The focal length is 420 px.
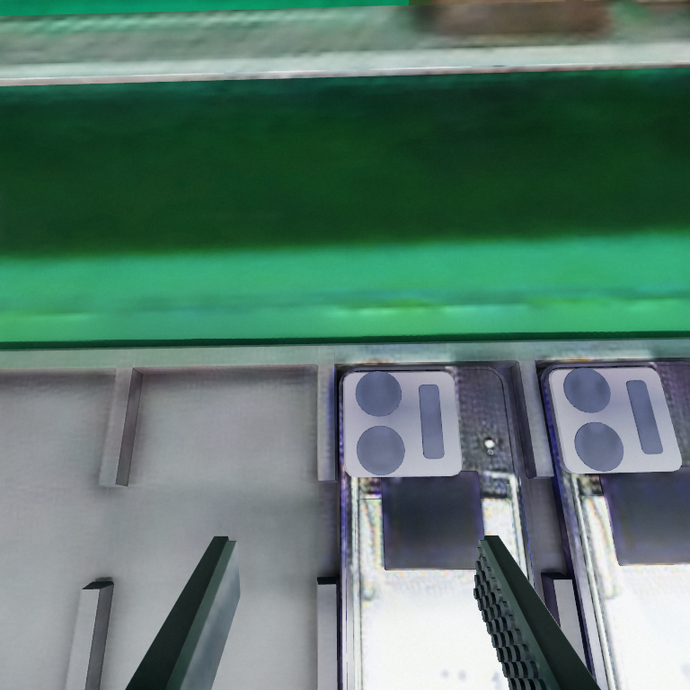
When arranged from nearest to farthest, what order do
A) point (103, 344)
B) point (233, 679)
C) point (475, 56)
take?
point (233, 679) < point (103, 344) < point (475, 56)

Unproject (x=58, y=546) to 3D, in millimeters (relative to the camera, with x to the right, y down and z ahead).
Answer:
(-121, 85, 177)

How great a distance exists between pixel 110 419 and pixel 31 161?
196 mm

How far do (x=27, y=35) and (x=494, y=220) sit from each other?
350mm

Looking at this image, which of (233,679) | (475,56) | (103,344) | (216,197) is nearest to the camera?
(233,679)

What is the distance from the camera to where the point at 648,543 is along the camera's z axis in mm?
169

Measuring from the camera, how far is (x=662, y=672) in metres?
0.155

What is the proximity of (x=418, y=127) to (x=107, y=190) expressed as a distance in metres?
0.202

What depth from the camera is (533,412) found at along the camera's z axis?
7.31 inches

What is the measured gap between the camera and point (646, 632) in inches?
6.27

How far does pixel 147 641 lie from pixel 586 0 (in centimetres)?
47.1

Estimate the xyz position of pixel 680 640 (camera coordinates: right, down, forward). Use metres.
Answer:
(0.127, 0.112, 0.158)

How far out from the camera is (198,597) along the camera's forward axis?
0.105 meters

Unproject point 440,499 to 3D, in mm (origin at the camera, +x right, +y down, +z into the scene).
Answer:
(40, 65, 174)

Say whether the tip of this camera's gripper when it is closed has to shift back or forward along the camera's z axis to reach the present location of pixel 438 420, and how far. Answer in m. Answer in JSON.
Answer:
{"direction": "forward", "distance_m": 0.038}

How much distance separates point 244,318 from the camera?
0.232m

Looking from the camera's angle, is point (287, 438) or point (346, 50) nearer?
point (287, 438)

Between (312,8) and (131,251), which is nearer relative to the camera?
(131,251)

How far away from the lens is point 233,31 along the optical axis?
0.297 m

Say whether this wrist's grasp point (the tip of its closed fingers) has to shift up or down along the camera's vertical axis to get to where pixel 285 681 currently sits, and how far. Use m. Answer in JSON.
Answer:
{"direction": "down", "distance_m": 0.063}

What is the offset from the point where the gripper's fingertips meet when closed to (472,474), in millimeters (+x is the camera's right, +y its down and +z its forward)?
(50, -12, 35)

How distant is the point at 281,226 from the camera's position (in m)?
0.251

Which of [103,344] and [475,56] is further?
[475,56]

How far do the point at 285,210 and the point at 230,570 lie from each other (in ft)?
0.653

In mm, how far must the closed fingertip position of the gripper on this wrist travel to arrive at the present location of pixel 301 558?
45

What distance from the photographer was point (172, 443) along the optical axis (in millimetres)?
190

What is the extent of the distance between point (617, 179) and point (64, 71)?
37.2cm
